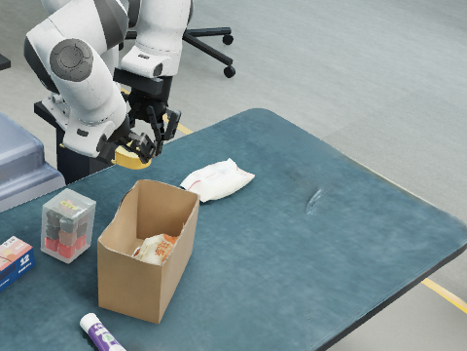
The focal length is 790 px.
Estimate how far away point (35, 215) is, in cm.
173.3
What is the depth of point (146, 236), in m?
1.69
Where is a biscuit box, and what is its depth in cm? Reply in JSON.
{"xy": [5, 261], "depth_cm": 154.0}
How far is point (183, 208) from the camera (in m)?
1.62
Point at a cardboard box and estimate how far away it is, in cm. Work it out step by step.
Pixel: (147, 201)
Edge pixels: (123, 313), (164, 183)
Apparent span = √((164 − 123)² + (313 − 183)²) = 136 px
True span ≈ 28.2 cm
Depth = focal length × true span / apparent span = 790 × 28.2 / 136 = 163.8 cm
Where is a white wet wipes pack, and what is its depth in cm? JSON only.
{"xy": [219, 175], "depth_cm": 187.9}
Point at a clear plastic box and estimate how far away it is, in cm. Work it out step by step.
Pixel: (72, 244)
Edge pixels: (40, 235), (91, 235)
Apparent span = 91 − 40 = 51 px
True span ≈ 10.2 cm
Depth = focal length × true span / apparent span = 790 × 10.2 / 51 = 158.0 cm
